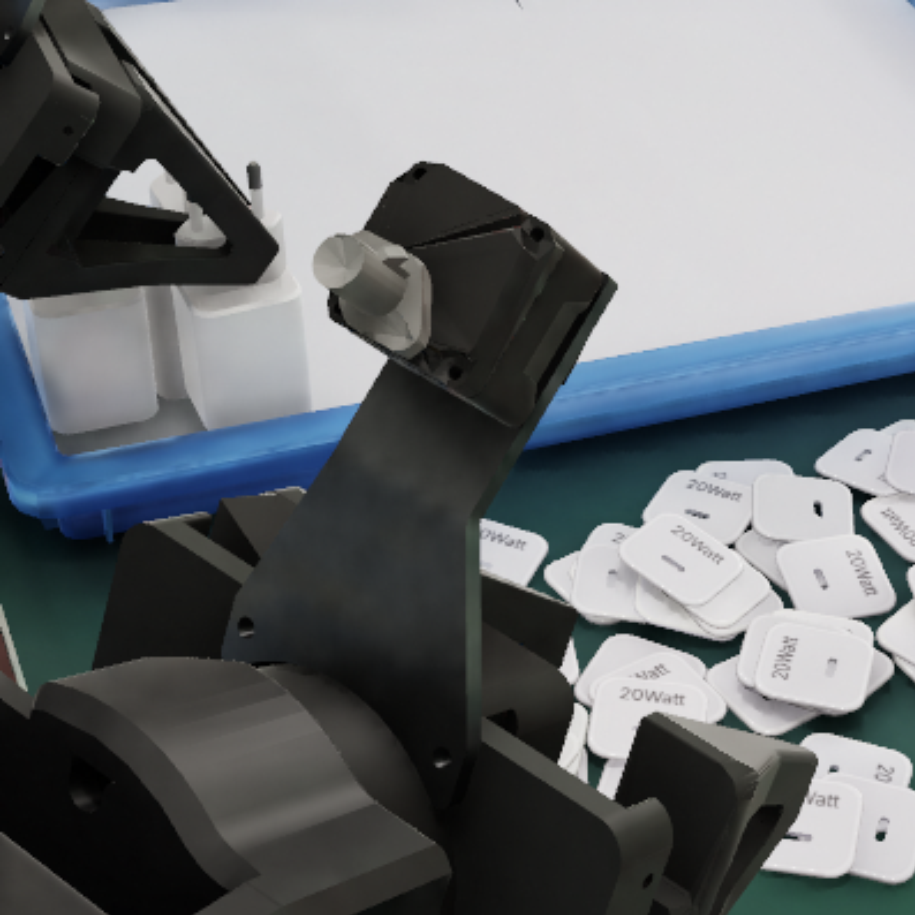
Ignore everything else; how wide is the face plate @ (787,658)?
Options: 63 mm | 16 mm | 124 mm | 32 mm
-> 32 mm
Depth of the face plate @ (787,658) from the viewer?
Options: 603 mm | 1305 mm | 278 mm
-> 603 mm
